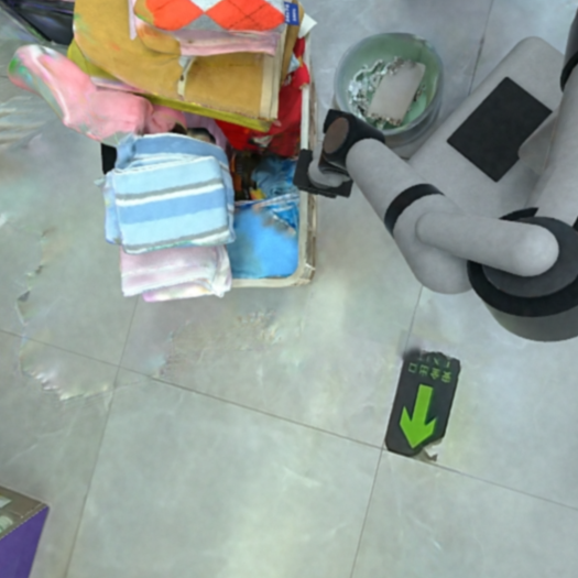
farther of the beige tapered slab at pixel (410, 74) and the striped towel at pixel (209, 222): The beige tapered slab.
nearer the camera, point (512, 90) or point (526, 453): Point (512, 90).
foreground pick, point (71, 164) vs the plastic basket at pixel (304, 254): The plastic basket at pixel (304, 254).
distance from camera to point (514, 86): 82.0 cm.
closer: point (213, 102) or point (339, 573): Point (213, 102).
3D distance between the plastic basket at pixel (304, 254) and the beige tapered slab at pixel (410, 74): 62.8 cm.
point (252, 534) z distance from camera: 112.1 cm.
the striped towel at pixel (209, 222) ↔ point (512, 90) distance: 74.7 cm.
